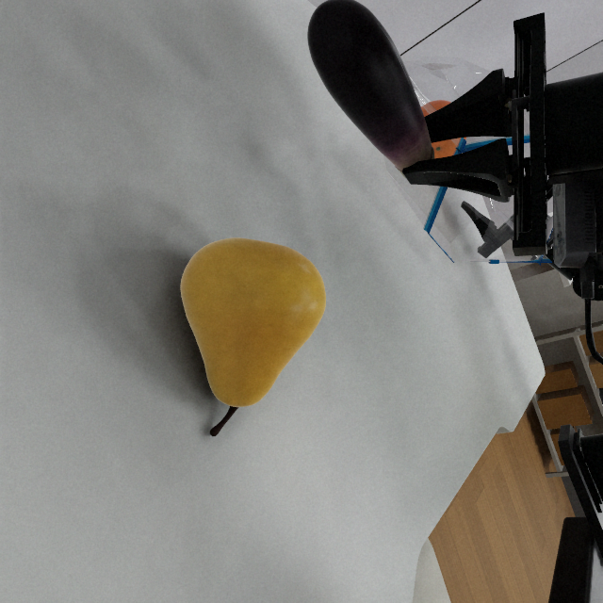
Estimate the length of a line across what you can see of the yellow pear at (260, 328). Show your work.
Physical size ≈ 6.4 cm
Edges: (197, 342), (323, 315)
Apparent size = √((323 − 197)² + (342 − 315)²) = 129 px
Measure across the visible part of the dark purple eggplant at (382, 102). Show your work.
Physical size ≈ 12.0 cm
Edges: (322, 2), (417, 160)
Apparent size = √((417 − 322)² + (160 − 2)²) = 184 px
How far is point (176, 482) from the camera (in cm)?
21.3
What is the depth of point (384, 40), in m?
0.26
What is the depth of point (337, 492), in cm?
30.4
